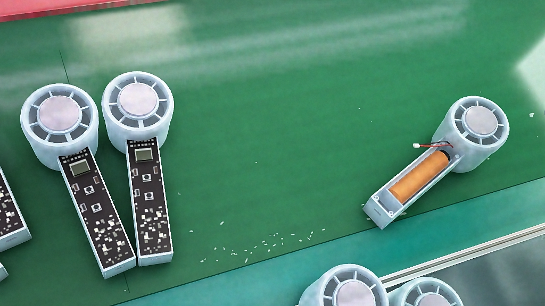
[request] Of the handheld fan at 467,149 and the spot at pixel 97,205, which one is farther from the camera?
A) the spot at pixel 97,205
B) the handheld fan at 467,149
[reply] B) the handheld fan at 467,149
[request] What distance is there between the handheld fan at 467,149 and the spot at pixel 97,205?
A) 512 millimetres
B) 323 millimetres
[reply] B) 323 millimetres
[request] Depth estimate for the spot at pixel 448,238, please.
A) 533 millimetres
B) 145 millimetres
C) 278 millimetres
D) 76 millimetres
[reply] A) 533 millimetres
[request] Need depth of the spot at pixel 271,196 from the camera.
A) 519 millimetres
B) 109 millimetres
C) 238 millimetres
[reply] A) 519 millimetres
[request] How far away does the spot at pixel 347,211 sit from the point where this was shot?
A) 3268 millimetres
B) 1779 millimetres
C) 527 millimetres
D) 969 millimetres
[reply] C) 527 millimetres
[request] Does the camera see the spot at pixel 333,67 at a greater distance than the spot at pixel 416,255?
A) Yes
B) No
[reply] A) Yes
